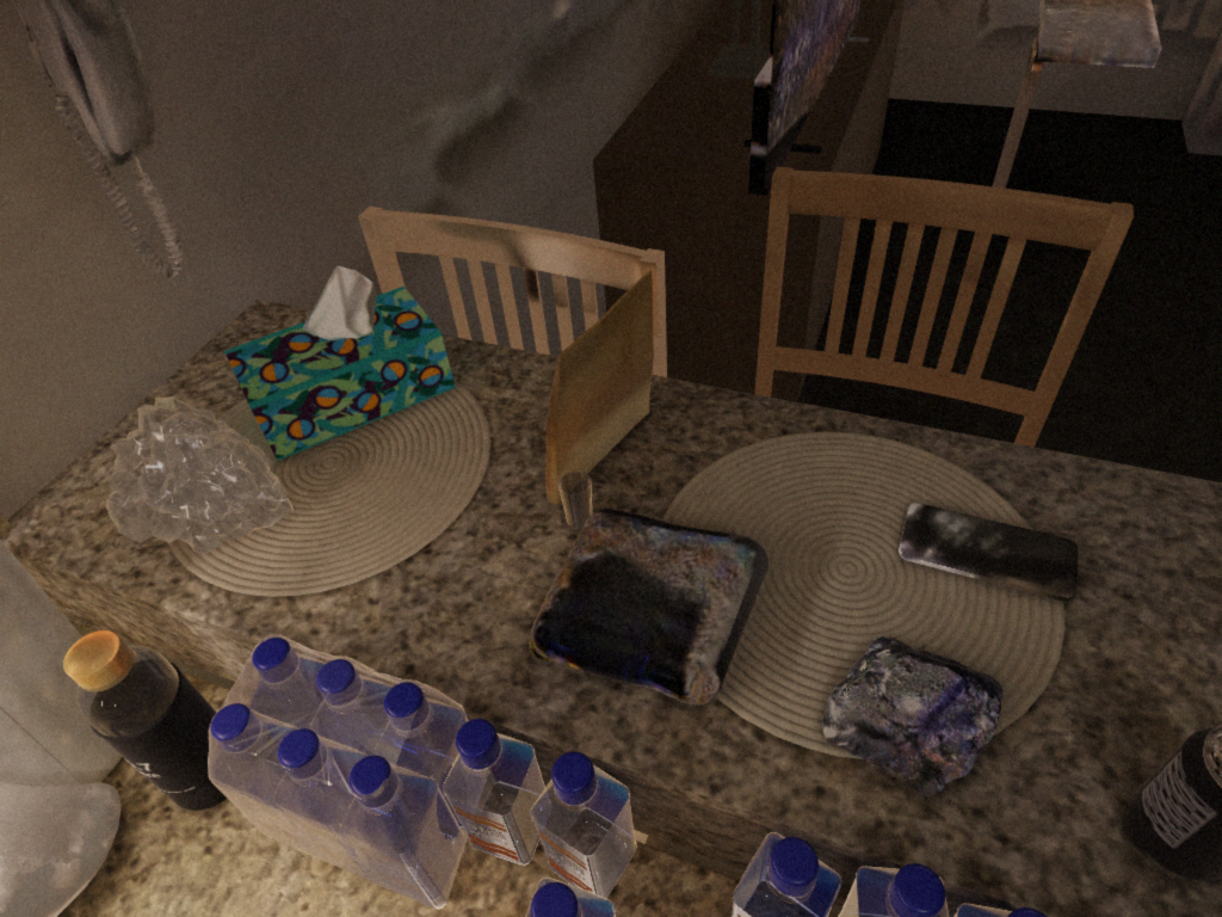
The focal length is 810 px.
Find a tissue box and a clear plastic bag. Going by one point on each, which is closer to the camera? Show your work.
Tissue box: pixel (331, 376), depth ~ 88.0 cm
Clear plastic bag: pixel (154, 494), depth ~ 79.4 cm
Comparison: 79.4 < 88.0
Closer to the camera: clear plastic bag
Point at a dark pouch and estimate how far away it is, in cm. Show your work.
Location: (629, 580)
Opposite edges: (558, 573), (744, 628)
Apparent size = sqrt((744 - 558)**2 + (628 - 573)**2) = 194 px
Physical size ~ 16.8 cm
Depth = focal length * physical size / apparent size = 810 * 16.8 / 194 = 70.1 cm
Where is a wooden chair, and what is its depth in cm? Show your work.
Location: (856, 196)
Opposite edges: (763, 285), (1087, 325)
Apparent size = sqrt((1087 - 763)**2 + (325 - 285)**2) = 326 px
Physical size ~ 44.3 cm
Depth = focal length * physical size / apparent size = 810 * 44.3 / 326 = 110.1 cm
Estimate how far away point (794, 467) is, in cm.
84.8
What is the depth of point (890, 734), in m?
0.618
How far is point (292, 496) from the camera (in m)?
0.871
